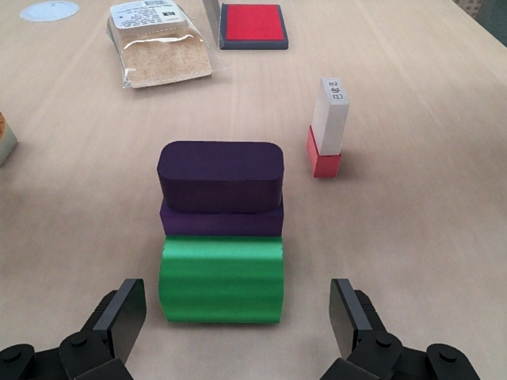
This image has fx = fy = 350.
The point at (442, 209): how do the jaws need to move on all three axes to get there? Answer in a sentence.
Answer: Relative to the gripper's fingertips, the point at (442, 209) is positioned 5.6 in right, 0.3 in up and 3.6 in forward.
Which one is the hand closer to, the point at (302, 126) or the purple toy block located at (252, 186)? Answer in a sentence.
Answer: Between the point at (302, 126) and the purple toy block located at (252, 186), my fingertips are closest to the purple toy block located at (252, 186).
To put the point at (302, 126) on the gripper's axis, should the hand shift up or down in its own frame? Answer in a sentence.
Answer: For pointing at the point at (302, 126), the required vertical shift in the tool frame is up.
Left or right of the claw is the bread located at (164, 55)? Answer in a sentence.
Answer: Aligning the TCP with the bread located at (164, 55) requires a shift to the left.
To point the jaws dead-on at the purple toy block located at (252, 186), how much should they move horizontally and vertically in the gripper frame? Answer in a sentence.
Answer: The sideways and vertical offset from the gripper's axis to the purple toy block located at (252, 186) is 0.3 in right and 1.9 in up.
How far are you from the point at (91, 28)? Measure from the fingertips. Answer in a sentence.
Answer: The distance separating the point at (91, 28) from the fingertips is 17.3 in.
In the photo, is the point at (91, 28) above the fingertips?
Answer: Yes.
